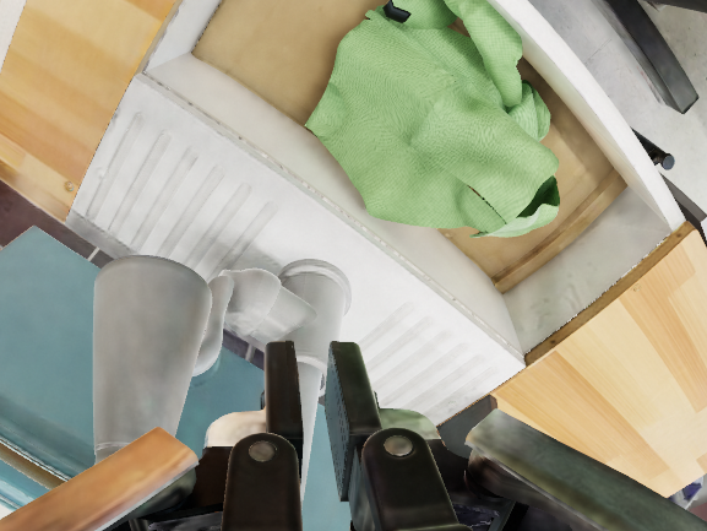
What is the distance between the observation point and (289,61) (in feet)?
0.995

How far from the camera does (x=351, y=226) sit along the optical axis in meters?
0.271

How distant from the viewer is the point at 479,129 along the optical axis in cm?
26.6

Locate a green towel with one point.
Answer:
[423,137]

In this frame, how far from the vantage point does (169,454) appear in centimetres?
6.5

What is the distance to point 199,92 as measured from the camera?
0.256m

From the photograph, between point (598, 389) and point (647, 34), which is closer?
point (598, 389)

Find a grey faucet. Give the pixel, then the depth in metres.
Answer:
(169, 318), 0.119 metres

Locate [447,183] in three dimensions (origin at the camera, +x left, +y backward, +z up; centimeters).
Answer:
(-5.5, -26.5, 4.7)

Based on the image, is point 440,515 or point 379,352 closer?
point 440,515

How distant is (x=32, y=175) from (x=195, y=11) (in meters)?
0.150

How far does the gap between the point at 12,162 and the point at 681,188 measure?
1.137m

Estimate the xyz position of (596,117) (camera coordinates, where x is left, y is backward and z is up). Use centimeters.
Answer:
(-14.8, -24.5, 8.7)

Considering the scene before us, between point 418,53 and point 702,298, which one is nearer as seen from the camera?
point 418,53

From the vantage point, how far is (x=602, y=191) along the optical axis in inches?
13.47

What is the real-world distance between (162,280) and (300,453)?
0.067 m

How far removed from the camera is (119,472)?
0.192 feet

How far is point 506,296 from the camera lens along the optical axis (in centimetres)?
39.9

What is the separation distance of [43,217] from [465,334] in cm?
29.8
